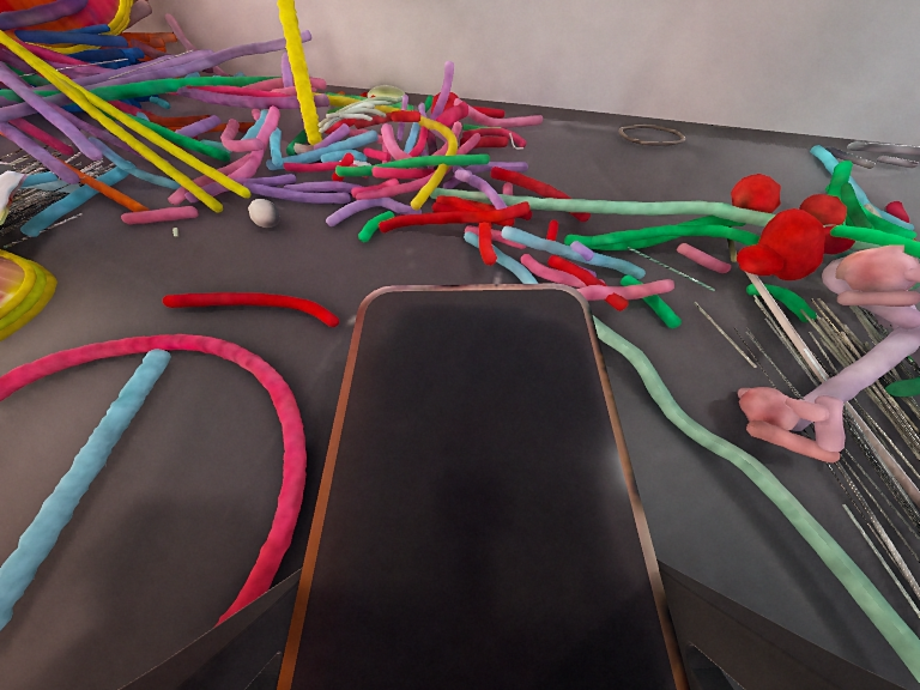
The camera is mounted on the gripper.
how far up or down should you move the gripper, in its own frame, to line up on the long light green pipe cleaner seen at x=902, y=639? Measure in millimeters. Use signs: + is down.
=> 30
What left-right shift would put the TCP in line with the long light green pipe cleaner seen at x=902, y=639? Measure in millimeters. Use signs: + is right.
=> 129
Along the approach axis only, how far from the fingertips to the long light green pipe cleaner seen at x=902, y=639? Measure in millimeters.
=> 12
